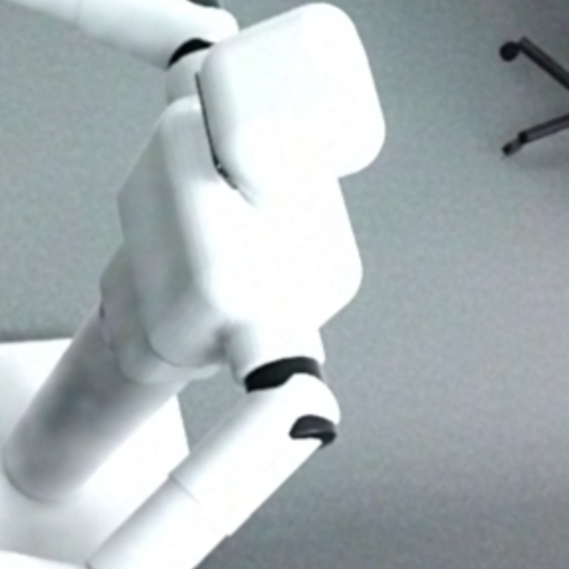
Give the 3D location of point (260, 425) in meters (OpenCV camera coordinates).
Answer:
(-0.024, 0.142, 1.139)

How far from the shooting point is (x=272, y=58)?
1.063 meters

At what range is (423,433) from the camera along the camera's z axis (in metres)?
2.793

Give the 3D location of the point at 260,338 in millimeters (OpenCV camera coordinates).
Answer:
(-25, 56, 1179)

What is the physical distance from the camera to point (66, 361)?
5.336 ft

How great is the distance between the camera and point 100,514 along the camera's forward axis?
2.024 metres

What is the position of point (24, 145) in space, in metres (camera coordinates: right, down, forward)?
(-0.612, -0.328, 2.658)

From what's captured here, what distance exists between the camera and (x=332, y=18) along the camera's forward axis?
1069mm

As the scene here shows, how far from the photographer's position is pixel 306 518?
2531mm

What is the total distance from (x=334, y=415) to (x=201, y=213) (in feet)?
0.826

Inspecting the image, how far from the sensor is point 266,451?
44.60 inches

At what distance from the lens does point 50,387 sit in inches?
66.95

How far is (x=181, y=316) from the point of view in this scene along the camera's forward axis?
4.022ft
